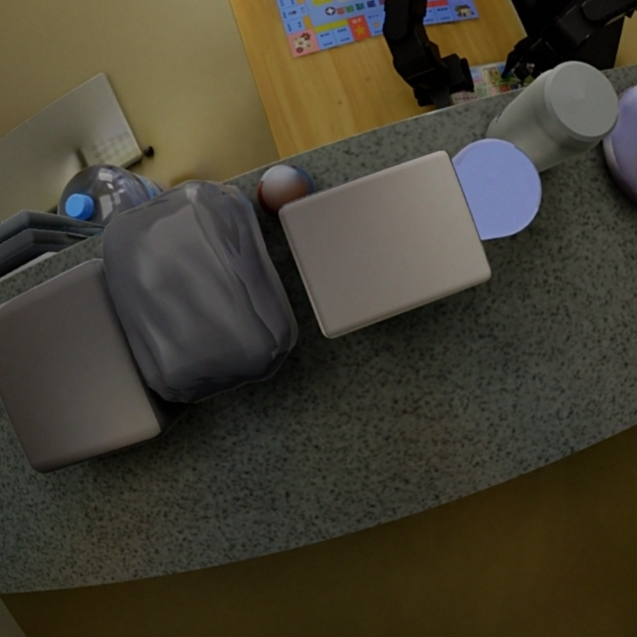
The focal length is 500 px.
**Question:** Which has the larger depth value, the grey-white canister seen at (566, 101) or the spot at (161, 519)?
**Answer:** The spot at (161, 519)

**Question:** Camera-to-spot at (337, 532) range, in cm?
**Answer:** 60.9cm

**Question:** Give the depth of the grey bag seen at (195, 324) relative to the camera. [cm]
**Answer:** 43.5cm

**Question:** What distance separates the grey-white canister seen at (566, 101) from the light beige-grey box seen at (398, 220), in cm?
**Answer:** 18.6cm

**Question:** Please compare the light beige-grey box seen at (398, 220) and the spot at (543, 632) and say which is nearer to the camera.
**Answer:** The light beige-grey box seen at (398, 220)

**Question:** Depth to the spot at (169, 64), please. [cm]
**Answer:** 145.3cm

